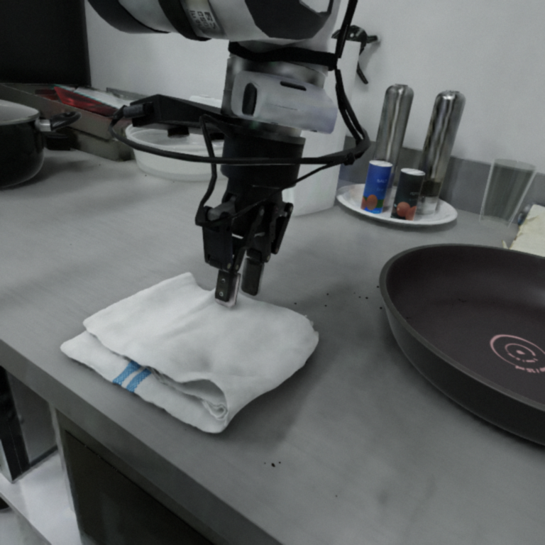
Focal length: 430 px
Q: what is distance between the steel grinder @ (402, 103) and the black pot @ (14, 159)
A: 67.1 centimetres
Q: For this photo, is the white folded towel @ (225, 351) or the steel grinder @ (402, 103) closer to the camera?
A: the white folded towel
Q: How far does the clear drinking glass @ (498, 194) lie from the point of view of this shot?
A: 76.7 centimetres
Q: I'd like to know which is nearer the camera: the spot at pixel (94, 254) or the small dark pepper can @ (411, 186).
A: the spot at pixel (94, 254)
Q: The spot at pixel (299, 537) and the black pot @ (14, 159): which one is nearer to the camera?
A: the spot at pixel (299, 537)
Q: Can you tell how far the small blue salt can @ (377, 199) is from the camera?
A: 78.6 centimetres
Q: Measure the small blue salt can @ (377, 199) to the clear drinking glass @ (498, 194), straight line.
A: 21.3 centimetres
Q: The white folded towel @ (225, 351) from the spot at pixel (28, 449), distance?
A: 55.1 centimetres
